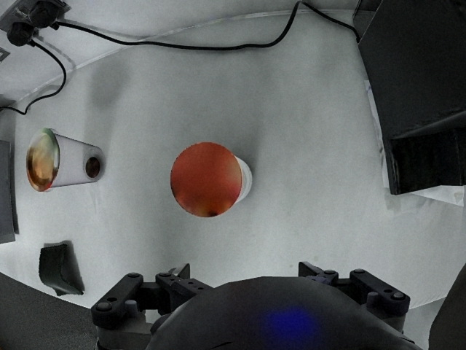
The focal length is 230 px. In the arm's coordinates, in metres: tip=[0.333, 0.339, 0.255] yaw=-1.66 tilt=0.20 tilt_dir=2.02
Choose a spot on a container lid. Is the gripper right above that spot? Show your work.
Container lid: at (194, 179)
Going straight down, the gripper lands at: (258, 228)
Gap right in the image ≈ -0.058 m
Gap up in the image ≈ 0.076 m
Image right, in the arm's axes = (cos(yaw), sin(yaw)) = (cos(-1.66), sin(-1.66)) = (-0.089, -0.996)
Image up, in the arm's axes = (-sin(yaw), cos(yaw)) = (0.996, -0.089)
Move = gap right * image right + gap up * image up = -0.058 * (-0.089, -0.996) + 0.076 * (0.996, -0.089) = (0.081, 0.051) m
Goal = tip + move = (0.333, 0.339) + (0.081, 0.051) = (0.414, 0.390) m
Distance to move = sqrt(0.081^2 + 0.051^2) = 0.096 m
Lined up (within 0.02 m)? 0.096 >= 0.02, so no
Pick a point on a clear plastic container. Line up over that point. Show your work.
Clear plastic container: at (77, 158)
Going straight down, the gripper lands at: (258, 228)
Gap right in the image ≈ -0.284 m
Gap up in the image ≈ 0.109 m
Image right, in the arm's axes = (cos(yaw), sin(yaw)) = (cos(-1.66), sin(-1.66)) = (-0.089, -0.996)
Image up, in the arm's axes = (-sin(yaw), cos(yaw)) = (0.996, -0.089)
Move = gap right * image right + gap up * image up = -0.284 * (-0.089, -0.996) + 0.109 * (0.996, -0.089) = (0.134, 0.273) m
Goal = tip + move = (0.333, 0.339) + (0.134, 0.273) = (0.467, 0.612) m
Distance to move = sqrt(0.134^2 + 0.273^2) = 0.304 m
Lined up to begin with (within 0.02 m)? 0.304 >= 0.02, so no
